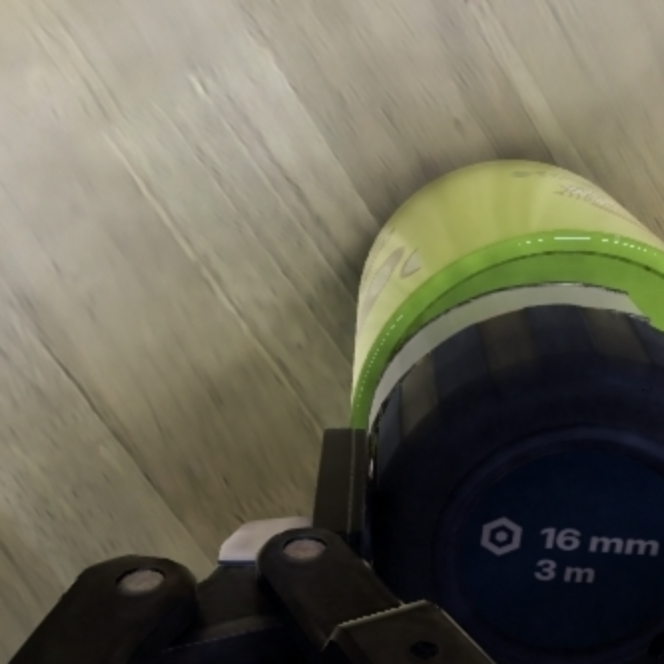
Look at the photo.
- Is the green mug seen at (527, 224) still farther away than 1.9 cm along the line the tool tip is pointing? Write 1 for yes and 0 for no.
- 1
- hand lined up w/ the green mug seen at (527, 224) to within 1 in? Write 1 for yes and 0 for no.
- 0
